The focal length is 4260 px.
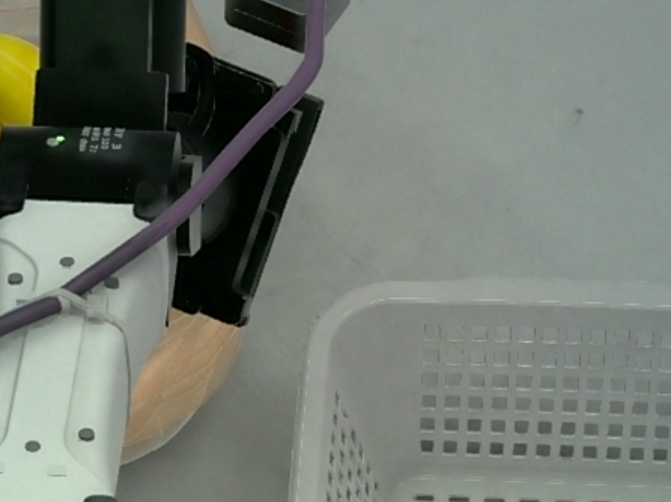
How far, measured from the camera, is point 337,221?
2.027m

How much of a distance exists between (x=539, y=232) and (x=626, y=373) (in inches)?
5.99

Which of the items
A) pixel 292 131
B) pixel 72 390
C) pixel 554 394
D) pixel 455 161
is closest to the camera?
pixel 72 390

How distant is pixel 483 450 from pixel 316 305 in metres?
0.125

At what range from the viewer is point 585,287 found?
1.870 meters

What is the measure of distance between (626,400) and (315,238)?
19.9 cm

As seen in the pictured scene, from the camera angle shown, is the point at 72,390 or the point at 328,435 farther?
the point at 328,435

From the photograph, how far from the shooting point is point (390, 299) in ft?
6.123

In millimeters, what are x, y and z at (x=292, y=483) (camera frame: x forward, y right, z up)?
(1811, -18, -99)

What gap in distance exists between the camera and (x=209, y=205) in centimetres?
169.7

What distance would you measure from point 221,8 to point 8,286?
2.023 feet

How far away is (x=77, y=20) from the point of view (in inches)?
63.58

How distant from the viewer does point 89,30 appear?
5.298ft

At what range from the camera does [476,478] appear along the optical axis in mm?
1931

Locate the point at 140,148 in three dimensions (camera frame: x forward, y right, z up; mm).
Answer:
(1569, -72, 38)

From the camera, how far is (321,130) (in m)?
2.060

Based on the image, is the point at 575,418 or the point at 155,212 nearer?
the point at 155,212
